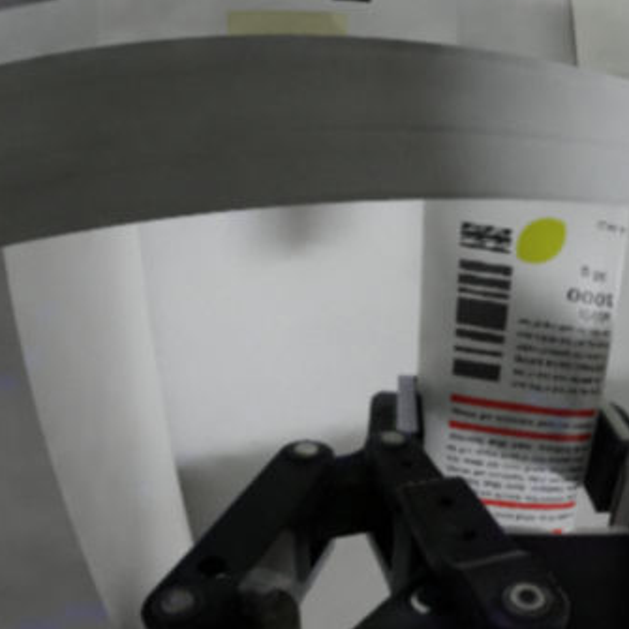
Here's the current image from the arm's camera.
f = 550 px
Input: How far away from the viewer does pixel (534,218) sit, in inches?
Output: 4.5 in
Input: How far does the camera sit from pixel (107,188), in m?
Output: 0.050 m
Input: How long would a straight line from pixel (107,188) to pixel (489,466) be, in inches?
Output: 4.7 in
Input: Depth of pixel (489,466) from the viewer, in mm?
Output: 135 mm
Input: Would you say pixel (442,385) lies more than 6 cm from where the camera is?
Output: Yes
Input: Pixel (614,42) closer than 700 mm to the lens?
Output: Yes
